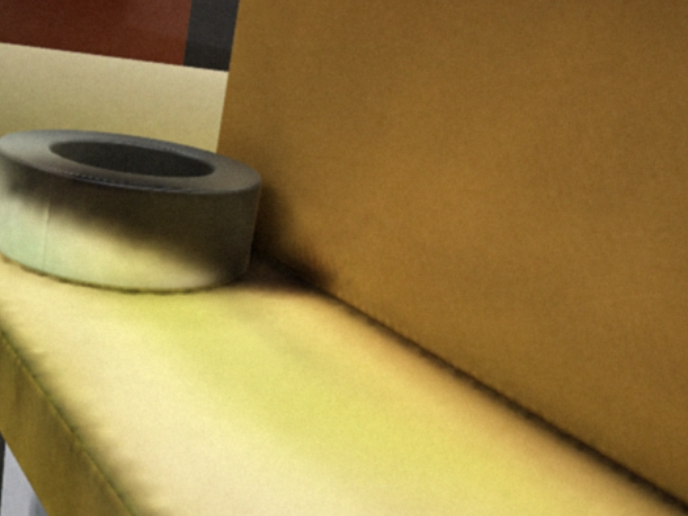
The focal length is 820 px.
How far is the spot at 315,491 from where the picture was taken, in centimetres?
About 9.3 centimetres.

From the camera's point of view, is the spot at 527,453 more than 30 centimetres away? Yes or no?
No.

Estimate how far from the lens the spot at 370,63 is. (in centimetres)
About 14.9 centimetres.

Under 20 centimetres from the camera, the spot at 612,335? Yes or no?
Yes.

